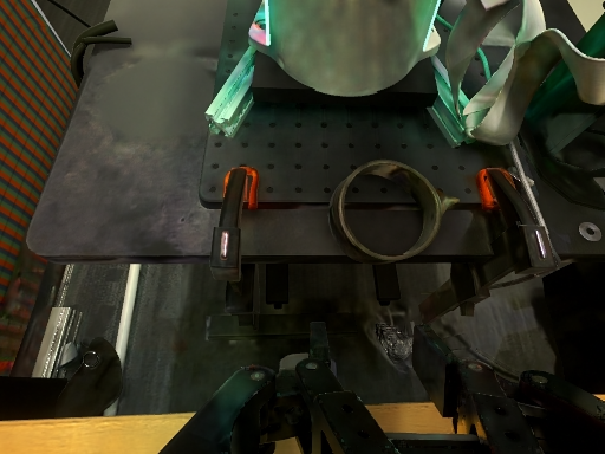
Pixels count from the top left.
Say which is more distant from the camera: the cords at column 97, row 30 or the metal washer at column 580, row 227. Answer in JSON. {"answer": "cords"}
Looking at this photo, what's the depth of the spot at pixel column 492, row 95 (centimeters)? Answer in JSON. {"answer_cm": 32}
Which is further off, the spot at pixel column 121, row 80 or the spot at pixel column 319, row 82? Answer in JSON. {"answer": "spot at pixel column 121, row 80"}
